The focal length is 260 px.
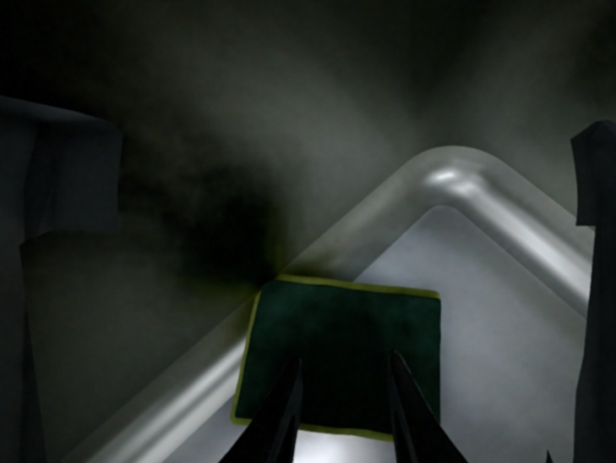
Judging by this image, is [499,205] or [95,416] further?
[499,205]

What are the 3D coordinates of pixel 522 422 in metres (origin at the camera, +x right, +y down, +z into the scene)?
(0.117, 0.104, 0.113)

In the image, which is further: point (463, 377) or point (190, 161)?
point (463, 377)

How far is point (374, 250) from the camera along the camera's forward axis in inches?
6.21

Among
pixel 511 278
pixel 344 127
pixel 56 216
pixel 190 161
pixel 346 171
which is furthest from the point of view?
pixel 511 278

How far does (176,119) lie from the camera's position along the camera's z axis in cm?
5.4

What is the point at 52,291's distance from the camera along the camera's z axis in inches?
2.51

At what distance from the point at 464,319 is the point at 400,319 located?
0.053 m

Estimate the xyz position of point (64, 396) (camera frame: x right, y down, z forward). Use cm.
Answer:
(-7.3, 5.2, 9.3)

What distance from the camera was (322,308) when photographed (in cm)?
12.5

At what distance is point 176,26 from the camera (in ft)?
0.146

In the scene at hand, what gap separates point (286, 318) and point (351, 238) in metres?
0.061

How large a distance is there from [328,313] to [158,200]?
0.087m

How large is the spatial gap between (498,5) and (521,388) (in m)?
0.177

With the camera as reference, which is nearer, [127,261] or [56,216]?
[56,216]

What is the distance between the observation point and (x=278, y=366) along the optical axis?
11.8 centimetres

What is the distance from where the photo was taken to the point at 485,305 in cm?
13.5

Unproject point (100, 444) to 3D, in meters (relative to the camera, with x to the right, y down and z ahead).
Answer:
(-0.093, 0.100, 0.134)

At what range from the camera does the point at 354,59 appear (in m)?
0.069

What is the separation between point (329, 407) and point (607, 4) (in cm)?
18.0

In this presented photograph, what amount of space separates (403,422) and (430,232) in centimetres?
11.7

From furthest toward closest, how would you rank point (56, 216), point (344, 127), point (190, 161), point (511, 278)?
point (511, 278), point (344, 127), point (190, 161), point (56, 216)

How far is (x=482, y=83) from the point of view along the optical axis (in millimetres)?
108
